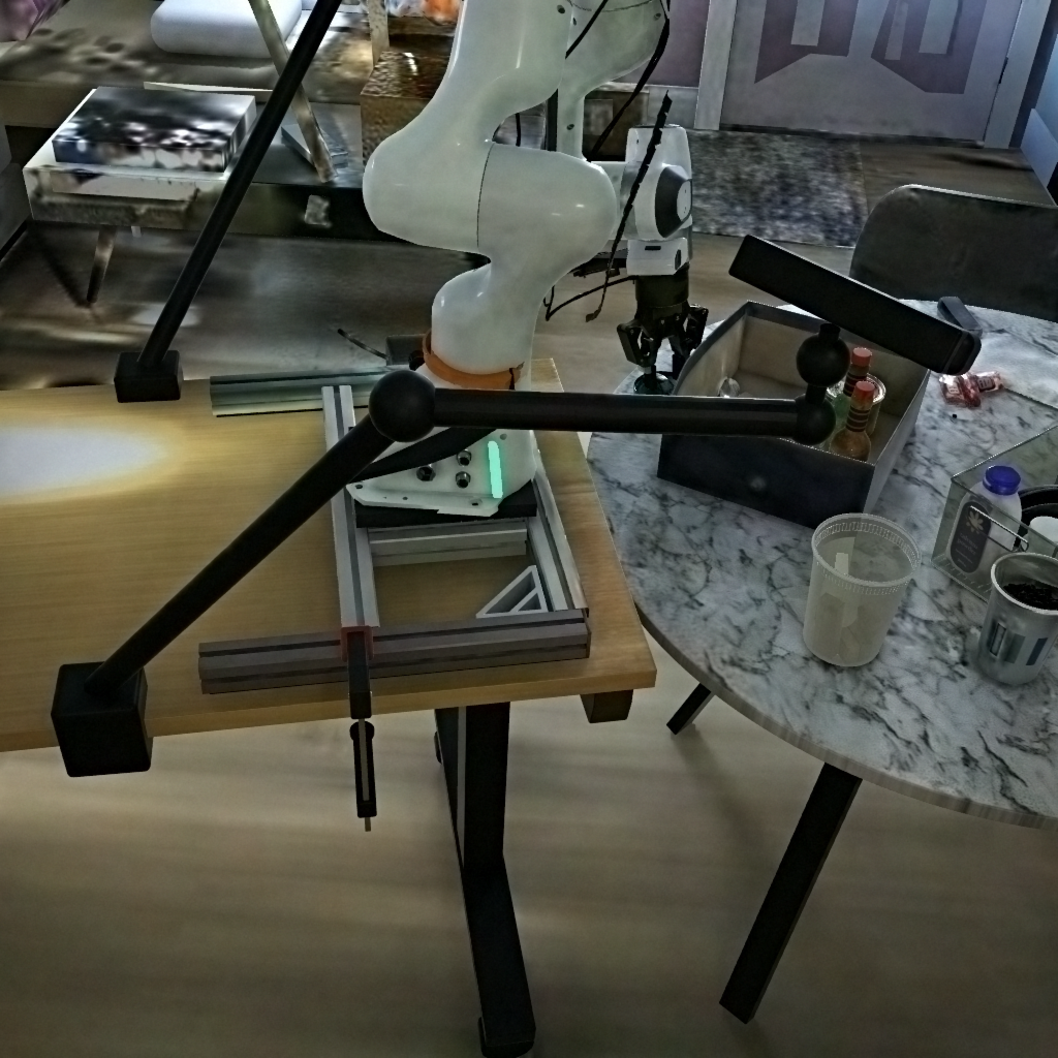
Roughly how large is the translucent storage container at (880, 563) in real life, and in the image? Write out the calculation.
Real span ≈ 16.8 cm
Edges: (815, 654), (883, 517)
Apparent span = sqrt((883 - 815)^2 + (654 - 517)^2) = 153 px
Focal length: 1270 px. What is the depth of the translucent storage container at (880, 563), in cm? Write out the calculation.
Depth = focal length * real span / apparent span = 1270 * 16.8 / 153 = 139.5 cm
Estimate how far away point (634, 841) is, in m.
2.124
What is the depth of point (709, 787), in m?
2.219
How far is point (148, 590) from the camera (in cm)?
138.6
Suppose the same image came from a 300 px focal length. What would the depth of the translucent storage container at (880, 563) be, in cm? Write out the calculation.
Depth = focal length * real span / apparent span = 300 * 16.8 / 153 = 32.9 cm
